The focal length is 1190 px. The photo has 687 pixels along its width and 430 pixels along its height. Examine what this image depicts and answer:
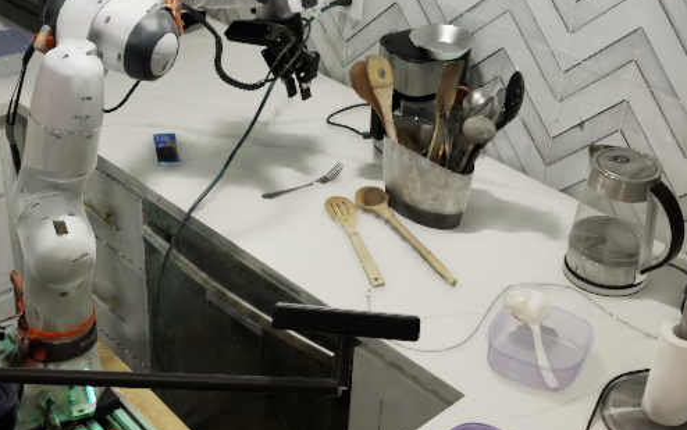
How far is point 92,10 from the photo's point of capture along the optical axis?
178.4cm

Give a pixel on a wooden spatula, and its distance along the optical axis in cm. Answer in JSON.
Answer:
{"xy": [448, 75], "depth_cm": 219.3}

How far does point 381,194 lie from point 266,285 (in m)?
0.315

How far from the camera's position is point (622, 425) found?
1.850m

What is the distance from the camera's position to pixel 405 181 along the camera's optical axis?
7.523 feet

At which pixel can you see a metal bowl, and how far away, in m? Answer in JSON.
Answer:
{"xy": [424, 36], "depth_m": 2.439}

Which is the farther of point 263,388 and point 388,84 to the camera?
point 388,84

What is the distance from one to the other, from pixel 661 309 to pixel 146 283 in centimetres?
109.2

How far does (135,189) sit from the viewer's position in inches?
95.83

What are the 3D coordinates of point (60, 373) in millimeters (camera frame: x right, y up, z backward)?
(-349, -196, -1463)

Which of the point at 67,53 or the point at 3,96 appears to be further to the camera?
the point at 3,96

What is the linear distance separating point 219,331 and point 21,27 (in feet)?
3.536

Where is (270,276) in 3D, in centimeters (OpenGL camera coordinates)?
(-13.5, -11.3, -219.1)

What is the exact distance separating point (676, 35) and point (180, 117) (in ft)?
3.589

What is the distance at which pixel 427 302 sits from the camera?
83.21 inches

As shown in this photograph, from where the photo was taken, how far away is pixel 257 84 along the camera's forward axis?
6.853 ft

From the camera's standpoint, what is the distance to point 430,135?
2356mm

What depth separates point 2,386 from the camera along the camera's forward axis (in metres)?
1.842

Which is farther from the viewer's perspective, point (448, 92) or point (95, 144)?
point (448, 92)

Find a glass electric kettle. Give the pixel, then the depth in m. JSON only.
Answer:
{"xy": [636, 187], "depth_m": 2.050}
